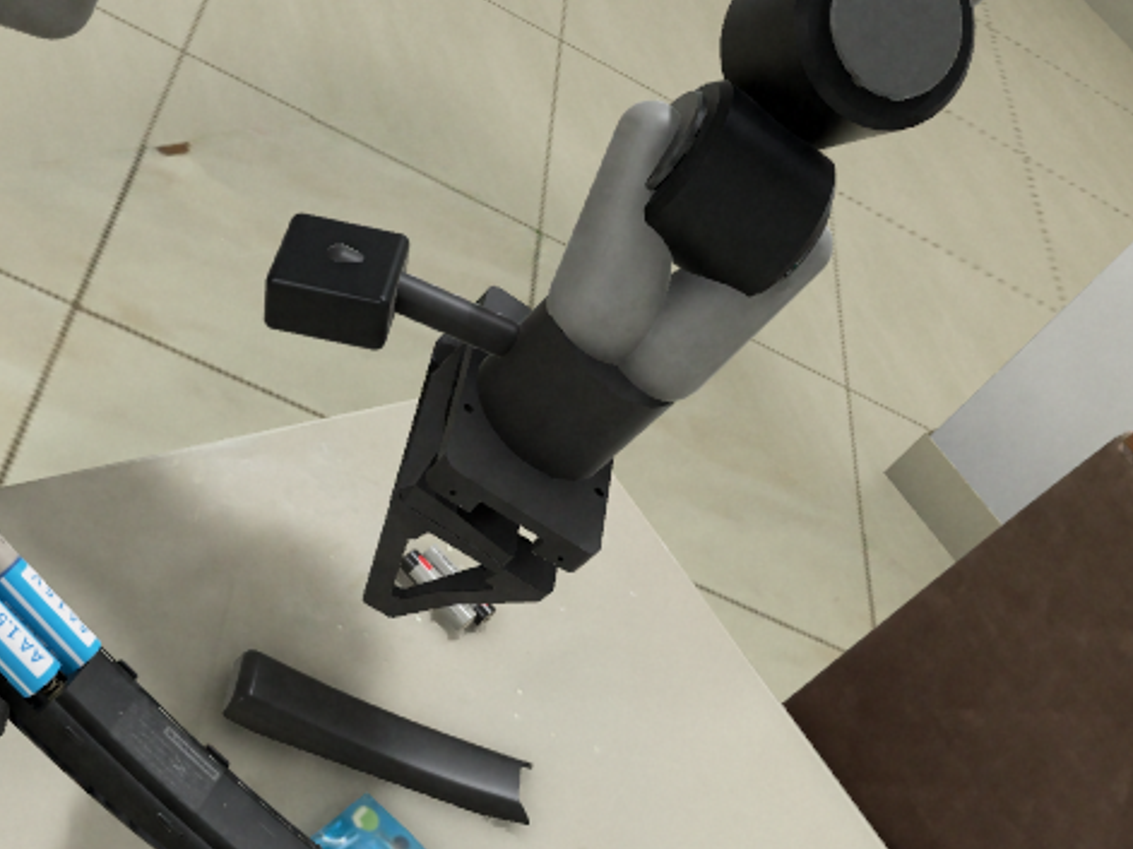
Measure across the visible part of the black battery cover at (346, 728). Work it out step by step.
Real size: about 15.5 cm
Edges: (230, 680), (519, 800)
Size in pixels = sqrt((519 - 230)^2 + (800 - 680)^2) = 313 px
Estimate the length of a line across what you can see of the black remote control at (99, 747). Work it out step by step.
Real size: about 3.4 cm
Edges: (69, 778), (151, 695)
Size in pixels = sqrt((151 - 69)^2 + (778 - 695)^2) = 117 px
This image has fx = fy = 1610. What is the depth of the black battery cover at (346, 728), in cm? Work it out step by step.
Distance = focal length * real size / size in pixels = 1610 * 15.5 / 313 = 79.7 cm
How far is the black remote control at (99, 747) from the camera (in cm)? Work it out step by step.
Distance = focal length * real size / size in pixels = 1610 * 3.4 / 117 = 46.8 cm
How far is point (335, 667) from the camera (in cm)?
80.5
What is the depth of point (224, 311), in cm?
214.8
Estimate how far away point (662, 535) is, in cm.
231.5
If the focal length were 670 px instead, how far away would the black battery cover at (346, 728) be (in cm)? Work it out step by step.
Distance = focal length * real size / size in pixels = 670 * 15.5 / 313 = 33.2 cm
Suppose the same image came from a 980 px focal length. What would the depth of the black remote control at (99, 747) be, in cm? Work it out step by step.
Distance = focal length * real size / size in pixels = 980 * 3.4 / 117 = 28.5 cm
